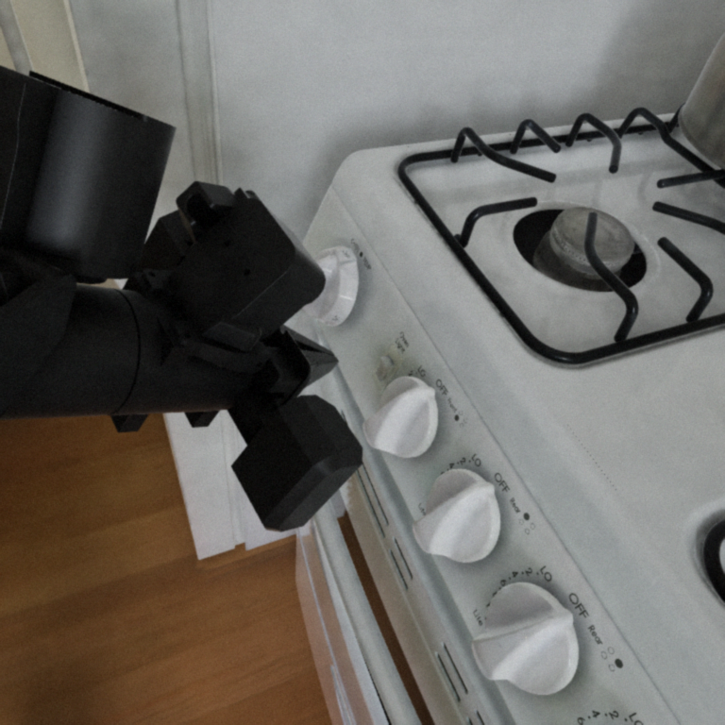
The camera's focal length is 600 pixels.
Of the stove knob at (518,643) and the burner grate at (673,332), the camera is closer to the stove knob.
Comparing the spot at pixel (636,705) and the spot at pixel (494,514), the smaller distance from the camera belongs to the spot at pixel (636,705).
distance from the burner grate at (673,332) to the stove knob at (518,643) is roughly 209 millimeters
The camera sees the spot at pixel (40,350) at a depth of 195 millimeters.
The spot at pixel (709,482) appears at a camera distance of 297 millimeters.
Straight-line distance, the spot at pixel (40,350) to the spot at pixel (494,514): 228 millimeters.
